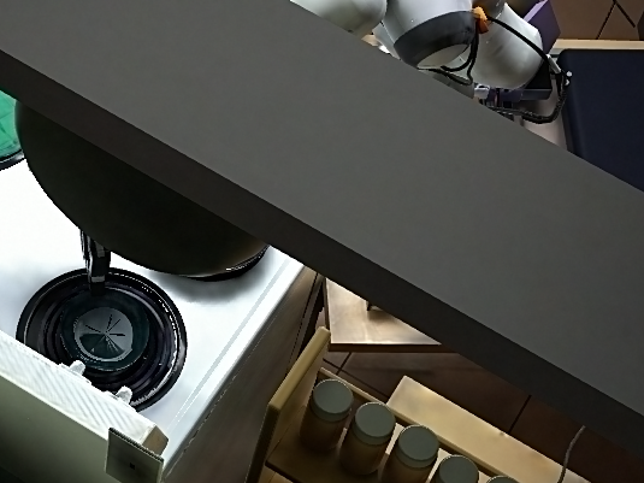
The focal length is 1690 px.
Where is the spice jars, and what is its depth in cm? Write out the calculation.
Position in the image: (418, 457)
Edge pixels: (390, 451), (430, 472)
Apparent size = √((430 - 390)² + (472 - 451)²) = 45 px
True size ≈ 4.3 cm
Distance = focal length × true size / apparent size = 1690 × 4.3 / 45 = 161.5 cm
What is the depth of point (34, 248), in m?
2.51
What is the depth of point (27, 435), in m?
2.23
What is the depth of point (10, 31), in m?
1.12
